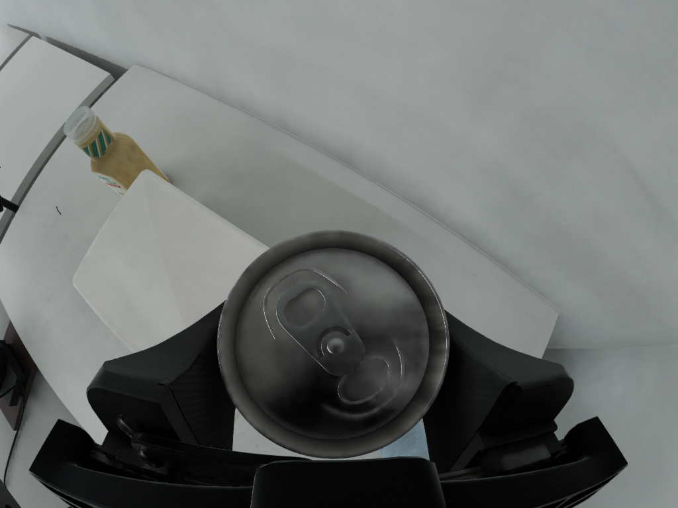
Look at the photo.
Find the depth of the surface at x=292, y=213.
41.7 centimeters
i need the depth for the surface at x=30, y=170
41.7 centimeters
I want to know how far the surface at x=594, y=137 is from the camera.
16.1 centimeters
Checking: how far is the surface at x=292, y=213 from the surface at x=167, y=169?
23.0 centimeters
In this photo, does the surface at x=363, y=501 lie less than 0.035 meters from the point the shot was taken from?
yes
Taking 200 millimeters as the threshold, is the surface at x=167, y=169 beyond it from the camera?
yes
